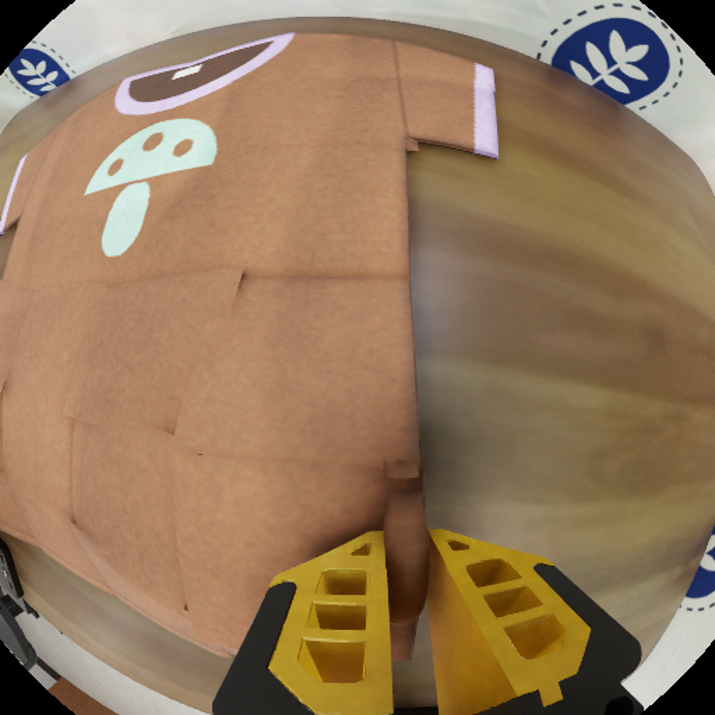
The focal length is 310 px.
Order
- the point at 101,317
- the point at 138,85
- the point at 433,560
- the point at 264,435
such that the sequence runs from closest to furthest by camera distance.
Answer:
1. the point at 433,560
2. the point at 264,435
3. the point at 101,317
4. the point at 138,85

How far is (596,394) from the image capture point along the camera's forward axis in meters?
0.133

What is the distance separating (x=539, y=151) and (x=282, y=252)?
6.66 inches

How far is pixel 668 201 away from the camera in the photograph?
144 millimetres

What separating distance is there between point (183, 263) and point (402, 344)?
10.9cm

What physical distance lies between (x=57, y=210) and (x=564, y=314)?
335 mm

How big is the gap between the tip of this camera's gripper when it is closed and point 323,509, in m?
0.026

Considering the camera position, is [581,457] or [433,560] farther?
[581,457]

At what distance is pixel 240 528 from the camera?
0.283ft

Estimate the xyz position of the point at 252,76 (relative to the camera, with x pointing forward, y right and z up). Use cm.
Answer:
(14.1, -7.0, 18.8)

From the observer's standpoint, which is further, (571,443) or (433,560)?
(571,443)

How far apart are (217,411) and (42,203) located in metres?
0.249

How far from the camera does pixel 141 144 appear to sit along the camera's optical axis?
137 mm

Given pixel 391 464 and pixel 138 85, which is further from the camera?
pixel 138 85

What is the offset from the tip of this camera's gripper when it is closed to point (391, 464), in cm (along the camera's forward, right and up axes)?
(0.4, -0.3, 2.5)

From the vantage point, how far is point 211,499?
88 millimetres

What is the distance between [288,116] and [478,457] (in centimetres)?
20.4

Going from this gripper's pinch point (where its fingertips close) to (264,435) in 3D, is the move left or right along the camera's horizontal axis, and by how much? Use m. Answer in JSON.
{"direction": "left", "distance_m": 0.043}

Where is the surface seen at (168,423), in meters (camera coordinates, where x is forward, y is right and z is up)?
(0.101, -0.071, -0.025)

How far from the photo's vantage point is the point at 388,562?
0.225 ft

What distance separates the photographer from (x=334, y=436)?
0.313ft

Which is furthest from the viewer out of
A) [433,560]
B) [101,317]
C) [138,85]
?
[138,85]

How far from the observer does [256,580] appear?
3.24 inches

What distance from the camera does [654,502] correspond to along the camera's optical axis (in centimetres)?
12.7

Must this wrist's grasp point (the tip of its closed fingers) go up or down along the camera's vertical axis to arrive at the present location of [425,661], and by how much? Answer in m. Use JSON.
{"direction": "down", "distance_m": 0.124}

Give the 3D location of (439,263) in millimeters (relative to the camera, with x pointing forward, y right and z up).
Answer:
(137, 38, 43)

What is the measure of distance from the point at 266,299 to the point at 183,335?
0.038m
